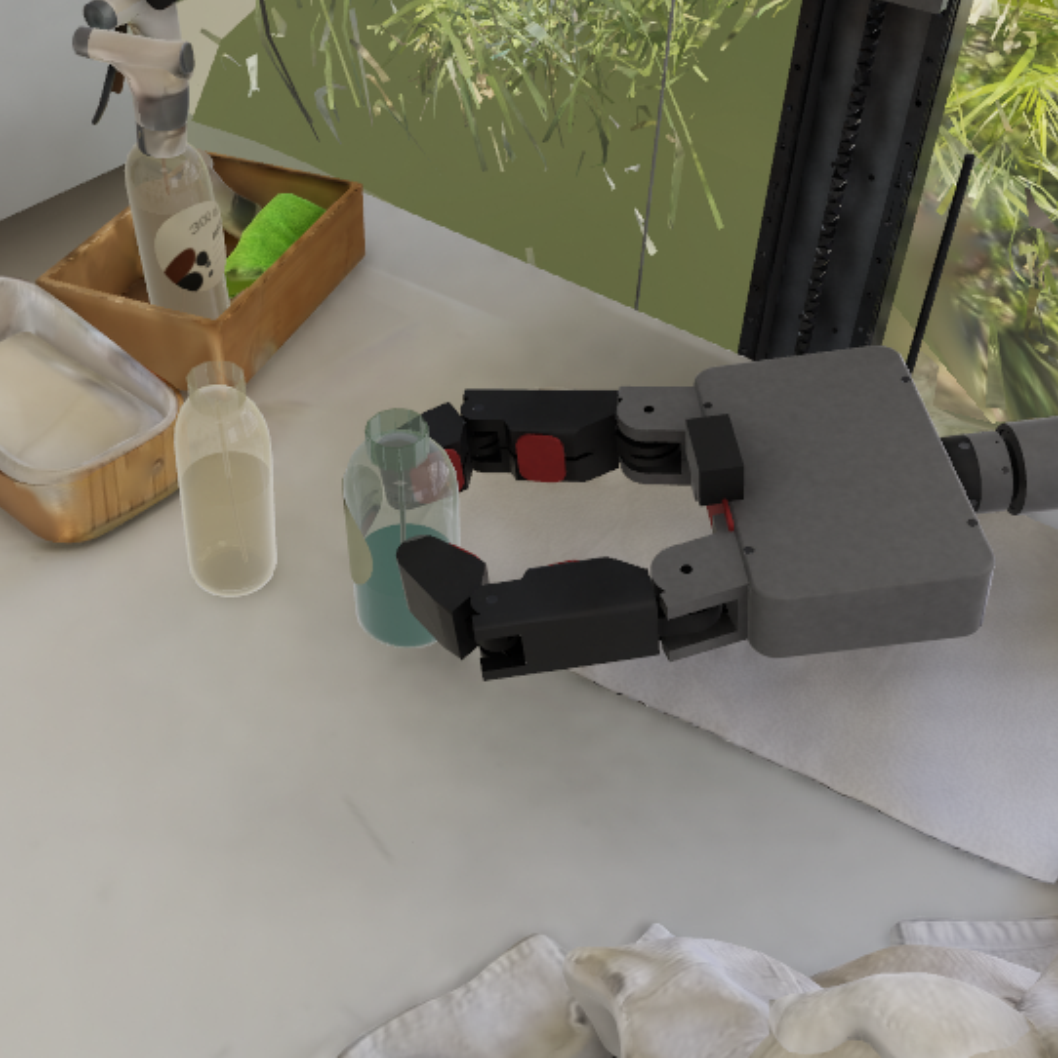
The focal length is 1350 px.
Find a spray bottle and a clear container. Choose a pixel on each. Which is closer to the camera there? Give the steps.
Spray bottle: pixel (186, 202), depth ≈ 93.0 cm
Clear container: pixel (225, 563), depth ≈ 81.2 cm
Depths: 81.2 < 93.0
Answer: clear container
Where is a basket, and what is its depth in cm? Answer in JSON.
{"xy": [116, 490], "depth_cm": 86.4}
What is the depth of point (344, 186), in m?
1.098
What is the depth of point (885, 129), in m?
1.272
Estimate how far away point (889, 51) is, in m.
1.232
